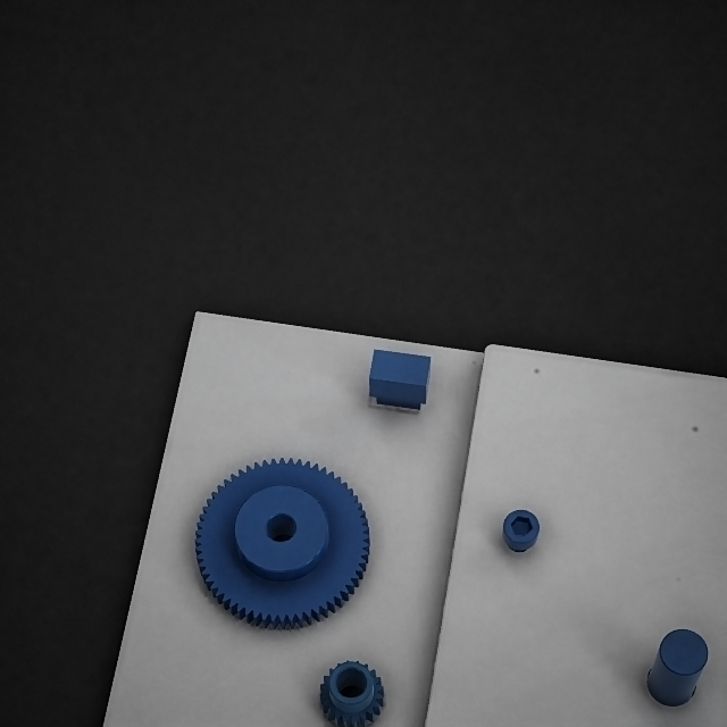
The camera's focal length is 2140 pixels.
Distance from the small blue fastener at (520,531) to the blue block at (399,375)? 7.3 centimetres
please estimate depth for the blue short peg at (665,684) 71.7 centimetres
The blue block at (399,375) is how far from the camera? 77.6 centimetres
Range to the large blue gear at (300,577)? 76.1 centimetres
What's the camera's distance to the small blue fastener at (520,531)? 75.2 centimetres
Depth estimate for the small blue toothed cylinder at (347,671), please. 73.9 centimetres
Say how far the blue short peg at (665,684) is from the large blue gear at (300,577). 13.5 centimetres
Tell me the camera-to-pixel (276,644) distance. 76.1 centimetres
